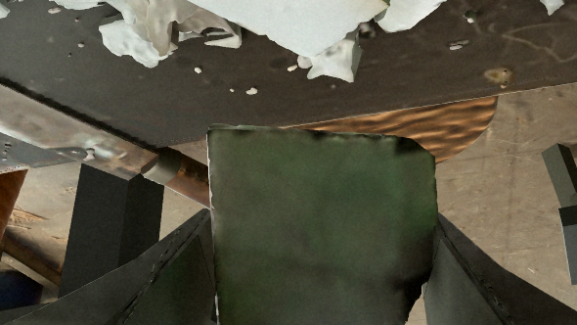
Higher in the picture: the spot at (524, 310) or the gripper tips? the gripper tips
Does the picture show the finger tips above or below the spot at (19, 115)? below
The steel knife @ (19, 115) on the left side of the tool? yes
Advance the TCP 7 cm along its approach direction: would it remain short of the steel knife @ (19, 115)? yes
